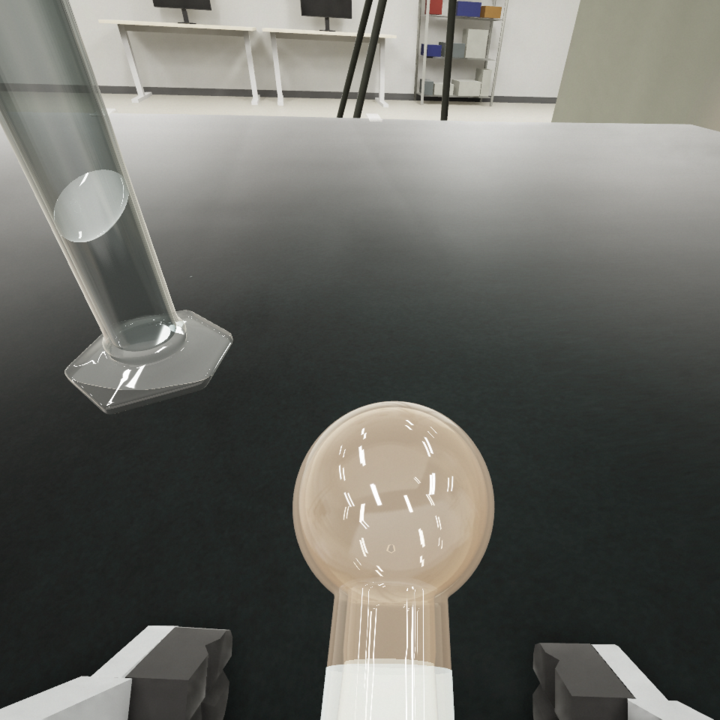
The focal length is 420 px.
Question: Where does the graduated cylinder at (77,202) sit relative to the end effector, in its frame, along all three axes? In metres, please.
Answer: Left: 0.093 metres, up: 0.111 metres, forward: 0.035 metres.

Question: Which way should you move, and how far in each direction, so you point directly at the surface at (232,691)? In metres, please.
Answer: Left: 0.033 metres, down: 0.012 metres.

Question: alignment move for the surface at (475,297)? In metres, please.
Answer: Right: 0.047 metres, up: 0.110 metres.

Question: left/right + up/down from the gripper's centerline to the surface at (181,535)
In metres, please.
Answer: Left: 0.058 metres, up: 0.014 metres.

